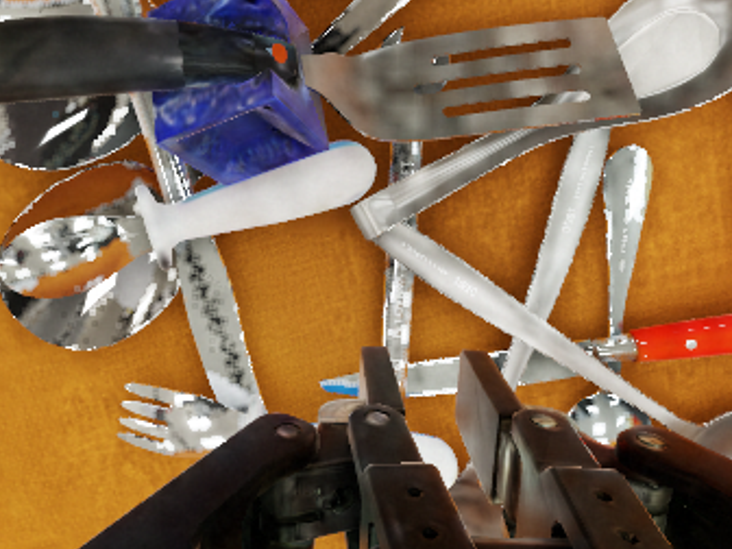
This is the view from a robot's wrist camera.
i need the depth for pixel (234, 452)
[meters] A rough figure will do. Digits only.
0.11
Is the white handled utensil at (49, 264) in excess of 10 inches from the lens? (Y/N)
N.
